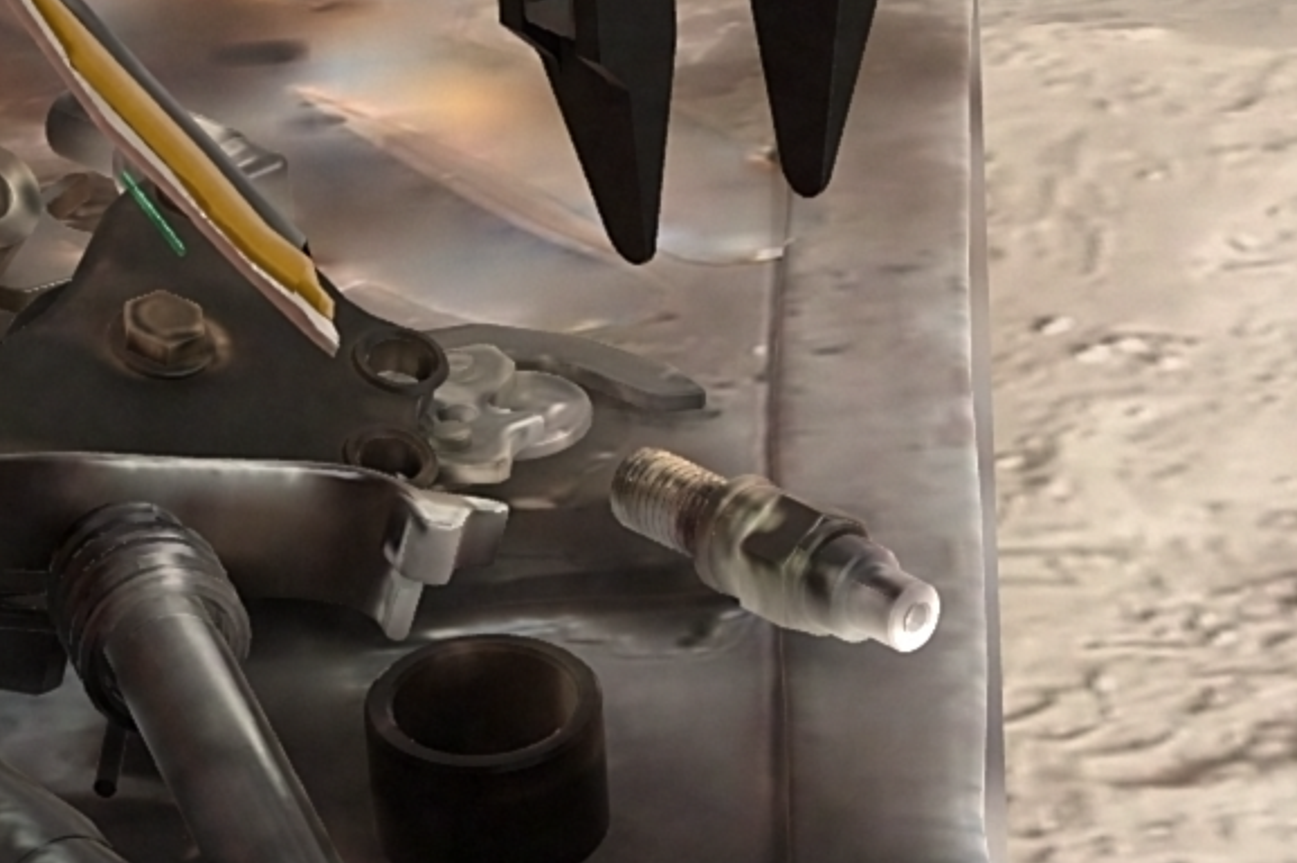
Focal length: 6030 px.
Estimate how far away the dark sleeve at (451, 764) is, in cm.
76.0
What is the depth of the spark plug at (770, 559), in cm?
78.4
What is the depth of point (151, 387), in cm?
82.4
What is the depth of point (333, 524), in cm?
80.4
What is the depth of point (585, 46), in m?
0.75
